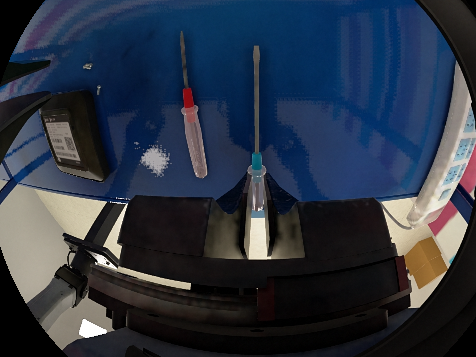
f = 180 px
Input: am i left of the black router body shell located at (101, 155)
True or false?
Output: False
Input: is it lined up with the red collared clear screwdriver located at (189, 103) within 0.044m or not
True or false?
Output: False
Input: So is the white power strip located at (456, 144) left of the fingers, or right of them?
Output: Right
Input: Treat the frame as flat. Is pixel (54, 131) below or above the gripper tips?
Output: Above
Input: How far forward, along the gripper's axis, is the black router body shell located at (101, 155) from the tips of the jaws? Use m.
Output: 0.019m
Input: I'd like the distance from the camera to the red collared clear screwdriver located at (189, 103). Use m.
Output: 0.131m
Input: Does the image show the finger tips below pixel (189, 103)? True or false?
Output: True
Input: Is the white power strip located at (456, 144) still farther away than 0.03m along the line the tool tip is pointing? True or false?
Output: False
